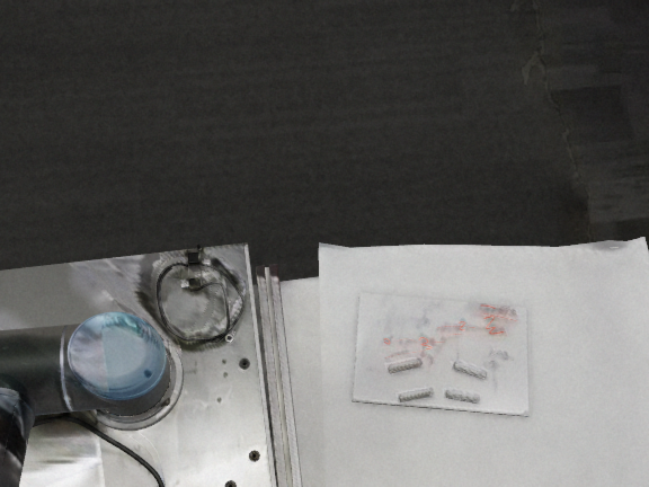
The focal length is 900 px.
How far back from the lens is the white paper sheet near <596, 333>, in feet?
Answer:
5.2 feet
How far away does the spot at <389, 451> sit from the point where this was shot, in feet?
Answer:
4.9 feet
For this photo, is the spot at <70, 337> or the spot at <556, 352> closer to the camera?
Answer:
the spot at <70, 337>
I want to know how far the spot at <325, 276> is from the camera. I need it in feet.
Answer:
5.3 feet
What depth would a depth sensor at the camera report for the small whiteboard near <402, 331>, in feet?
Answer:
5.2 feet
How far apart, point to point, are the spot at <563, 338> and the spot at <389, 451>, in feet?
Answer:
1.2 feet
